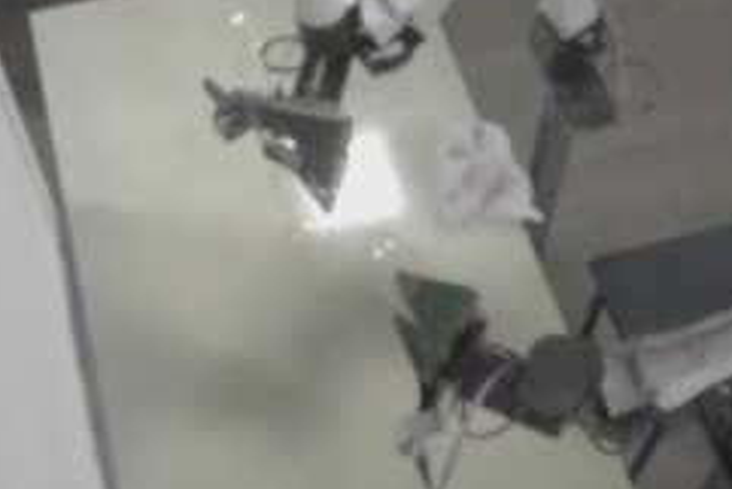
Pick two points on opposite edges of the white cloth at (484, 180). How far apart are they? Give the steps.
Physical span ≈ 13.4 cm
Opposite edges: (479, 121), (488, 221)
Span in pixels = √((488 - 479)² + (221 - 121)²) = 100 px
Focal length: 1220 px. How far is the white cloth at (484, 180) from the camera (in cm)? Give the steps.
Depth = focal length × physical span / span in pixels = 1220 × 13.4 / 100 = 163.5 cm
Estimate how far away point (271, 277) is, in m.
1.583
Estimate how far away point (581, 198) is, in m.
2.560
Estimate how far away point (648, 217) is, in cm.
254.4
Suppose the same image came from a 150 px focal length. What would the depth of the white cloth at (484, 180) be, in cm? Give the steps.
Depth = focal length × physical span / span in pixels = 150 × 13.4 / 100 = 20.1 cm
